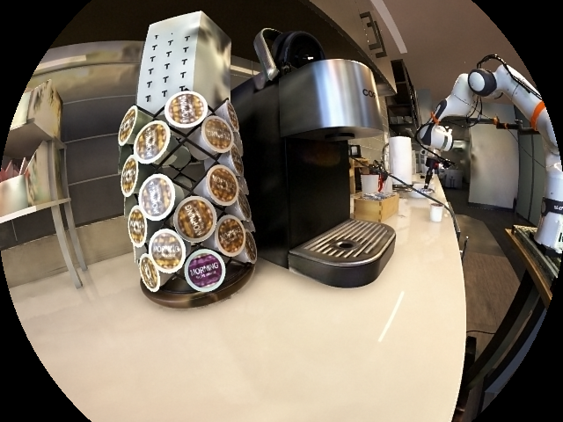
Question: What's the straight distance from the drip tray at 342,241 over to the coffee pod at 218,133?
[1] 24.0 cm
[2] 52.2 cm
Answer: [1]

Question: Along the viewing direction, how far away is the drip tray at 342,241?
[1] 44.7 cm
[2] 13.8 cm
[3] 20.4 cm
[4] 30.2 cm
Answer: [4]

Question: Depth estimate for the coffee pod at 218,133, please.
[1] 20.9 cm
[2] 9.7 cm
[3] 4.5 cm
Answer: [1]

